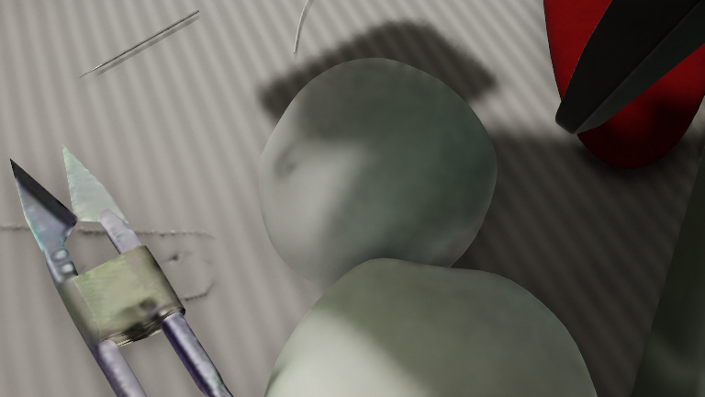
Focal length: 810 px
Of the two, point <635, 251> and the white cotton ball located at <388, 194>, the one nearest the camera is the white cotton ball located at <388, 194>.
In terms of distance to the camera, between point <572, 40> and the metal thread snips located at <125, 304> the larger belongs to point <572, 40>.
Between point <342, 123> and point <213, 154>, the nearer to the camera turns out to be point <342, 123>.
